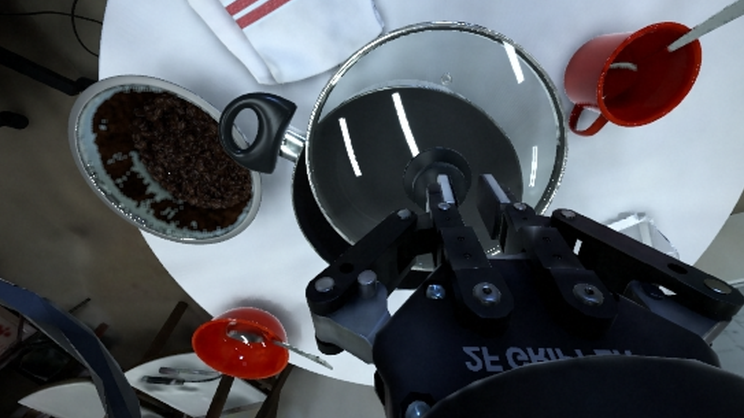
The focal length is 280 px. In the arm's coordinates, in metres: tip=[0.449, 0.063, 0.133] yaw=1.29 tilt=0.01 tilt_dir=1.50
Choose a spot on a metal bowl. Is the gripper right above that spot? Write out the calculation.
Metal bowl: at (103, 130)
Spot straight below the gripper: (445, 150)
Offset right in the picture ≈ -0.369 m
Offset up in the picture ≈ 0.000 m
Picture right, in the arm's axes = (cos(yaw), sin(yaw)) = (cos(1.29), sin(1.29)) = (0.277, 0.961)
Picture up, in the arm's axes = (-sin(yaw), cos(yaw)) = (-0.961, 0.277)
Move = offset right × picture right + offset up × picture up = -0.369 × (0.277, 0.961) + 0.000 × (-0.961, 0.277) = (-0.102, -0.355) m
Target = tip + move = (0.449, 0.063) + (-0.102, -0.355) = (0.347, -0.292) m
Distance to move = √((-0.102)² + (-0.355)²) = 0.369 m
Lined up (within 0.02 m)? 0.369 ≥ 0.02, so no
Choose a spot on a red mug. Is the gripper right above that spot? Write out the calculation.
Red mug: at (661, 87)
Spot straight below the gripper: (445, 150)
Offset right in the picture ≈ 0.234 m
Offset up in the picture ≈ 0.038 m
Picture right, in the arm's axes = (cos(yaw), sin(yaw)) = (cos(1.29), sin(1.29)) = (0.277, 0.961)
Picture up, in the arm's axes = (-sin(yaw), cos(yaw)) = (-0.961, 0.277)
Move = offset right × picture right + offset up × picture up = 0.234 × (0.277, 0.961) + 0.038 × (-0.961, 0.277) = (0.028, 0.235) m
Target = tip + move = (0.449, 0.063) + (0.028, 0.235) = (0.477, 0.298) m
Distance to move = √(0.028² + 0.235²) = 0.237 m
Lined up (within 0.02 m)? 0.237 ≥ 0.02, so no
